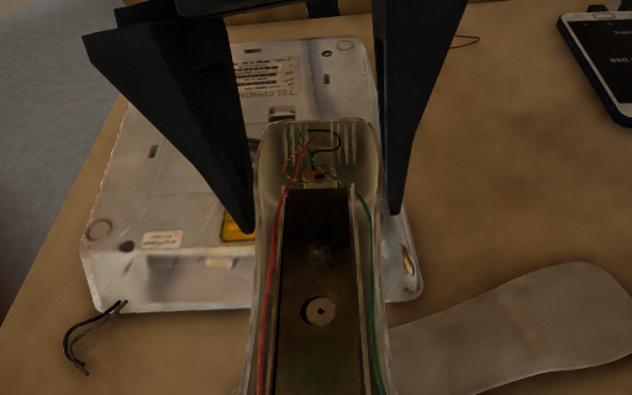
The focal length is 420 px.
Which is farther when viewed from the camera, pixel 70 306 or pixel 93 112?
pixel 93 112

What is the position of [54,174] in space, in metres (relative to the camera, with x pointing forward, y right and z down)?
(0.899, -0.559, -0.049)

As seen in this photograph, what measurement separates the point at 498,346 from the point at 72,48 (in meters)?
1.408

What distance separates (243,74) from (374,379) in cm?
24.1

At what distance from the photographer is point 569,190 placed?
0.260 m

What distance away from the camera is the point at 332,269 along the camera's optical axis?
12.9cm

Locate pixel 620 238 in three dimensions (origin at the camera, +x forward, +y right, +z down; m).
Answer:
(0.236, 0.171, 0.023)

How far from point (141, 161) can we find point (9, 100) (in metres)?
1.105

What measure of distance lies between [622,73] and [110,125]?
1.289 feet

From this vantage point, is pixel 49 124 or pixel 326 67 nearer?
pixel 326 67

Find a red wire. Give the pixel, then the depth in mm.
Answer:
[261,382], 106 mm

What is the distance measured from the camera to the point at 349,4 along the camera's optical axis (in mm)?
409

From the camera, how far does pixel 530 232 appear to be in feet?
0.795

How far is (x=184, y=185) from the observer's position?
0.772 ft

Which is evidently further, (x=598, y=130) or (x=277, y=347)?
(x=598, y=130)

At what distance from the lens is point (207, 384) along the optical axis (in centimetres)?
20.0

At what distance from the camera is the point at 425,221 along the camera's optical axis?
0.826 ft

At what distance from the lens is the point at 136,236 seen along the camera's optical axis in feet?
0.705
